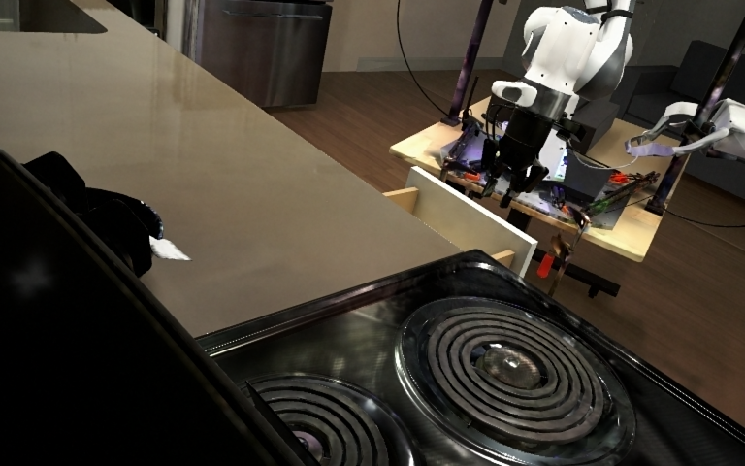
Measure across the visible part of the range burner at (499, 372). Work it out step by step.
True span ≈ 18.3 cm
Edge pixels: (425, 355), (603, 397)
Span in pixels = sqrt((603 - 425)^2 + (397 - 355)^2) = 183 px
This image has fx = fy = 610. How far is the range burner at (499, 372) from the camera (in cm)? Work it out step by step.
Depth = focal length * true span / span in pixels = 610 * 18.3 / 183 = 61.0 cm
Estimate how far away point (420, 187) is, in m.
1.149
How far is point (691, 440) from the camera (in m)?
0.599
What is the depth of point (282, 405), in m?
0.509
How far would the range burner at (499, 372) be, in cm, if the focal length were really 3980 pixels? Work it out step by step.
Depth = focal length * true span / span in pixels = 3980 * 18.3 / 183 = 398.0 cm
